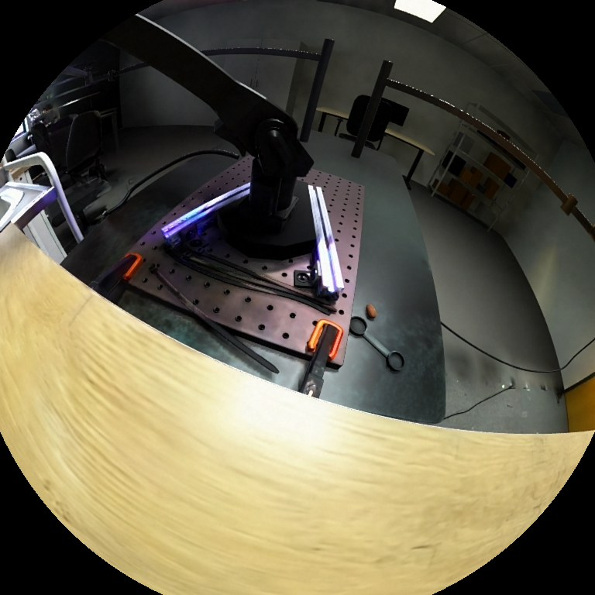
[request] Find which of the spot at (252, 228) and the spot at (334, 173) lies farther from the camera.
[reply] The spot at (334, 173).
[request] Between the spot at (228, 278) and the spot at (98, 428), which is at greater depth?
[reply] The spot at (228, 278).
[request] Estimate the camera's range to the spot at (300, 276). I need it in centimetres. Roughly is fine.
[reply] About 26 cm.
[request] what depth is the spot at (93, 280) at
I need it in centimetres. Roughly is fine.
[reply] About 22 cm.
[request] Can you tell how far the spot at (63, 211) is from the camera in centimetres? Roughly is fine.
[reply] About 21 cm.
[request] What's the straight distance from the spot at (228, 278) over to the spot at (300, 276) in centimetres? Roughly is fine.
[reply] About 8 cm.
